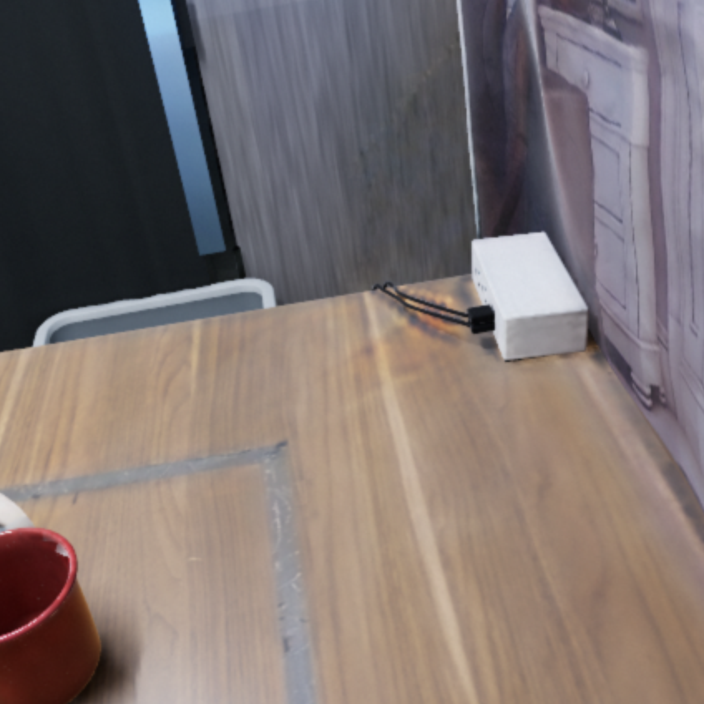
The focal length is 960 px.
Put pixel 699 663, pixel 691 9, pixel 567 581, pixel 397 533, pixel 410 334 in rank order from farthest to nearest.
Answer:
pixel 410 334 → pixel 397 533 → pixel 567 581 → pixel 699 663 → pixel 691 9

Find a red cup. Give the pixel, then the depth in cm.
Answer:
(32,631), 55.2 cm

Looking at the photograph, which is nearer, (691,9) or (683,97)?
(691,9)

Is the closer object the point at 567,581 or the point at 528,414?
the point at 567,581

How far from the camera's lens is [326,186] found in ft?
6.97

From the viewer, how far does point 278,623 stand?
2.067 feet

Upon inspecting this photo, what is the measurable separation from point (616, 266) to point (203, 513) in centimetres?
35.8

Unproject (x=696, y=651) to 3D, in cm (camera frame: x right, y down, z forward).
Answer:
(19.7, 17.2, 58.1)

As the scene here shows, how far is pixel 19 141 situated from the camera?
193.8 cm

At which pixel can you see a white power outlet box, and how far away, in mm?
(537, 279), 843 mm

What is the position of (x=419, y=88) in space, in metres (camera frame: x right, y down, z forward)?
(0.142, -0.561, 2.019)

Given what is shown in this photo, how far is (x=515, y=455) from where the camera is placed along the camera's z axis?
0.73 meters

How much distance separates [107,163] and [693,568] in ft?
5.33

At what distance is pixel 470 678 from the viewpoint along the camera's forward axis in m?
0.58

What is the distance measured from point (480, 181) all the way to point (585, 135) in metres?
0.35

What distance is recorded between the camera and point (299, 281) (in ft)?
7.40

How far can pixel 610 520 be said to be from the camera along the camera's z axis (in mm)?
670

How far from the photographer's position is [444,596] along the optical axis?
0.63 meters

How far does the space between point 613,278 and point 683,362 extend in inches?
4.85
